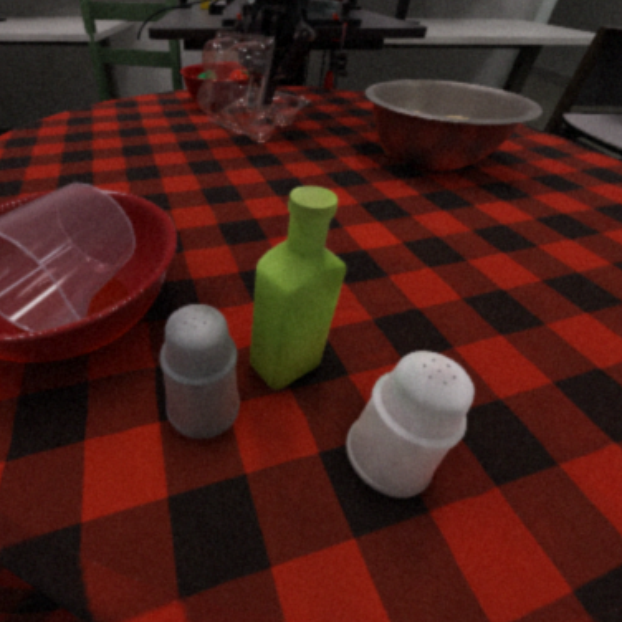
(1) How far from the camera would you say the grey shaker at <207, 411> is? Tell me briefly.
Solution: Around 180 millimetres.
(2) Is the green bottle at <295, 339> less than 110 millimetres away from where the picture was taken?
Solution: No.
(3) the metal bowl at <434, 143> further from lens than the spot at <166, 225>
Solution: Yes.
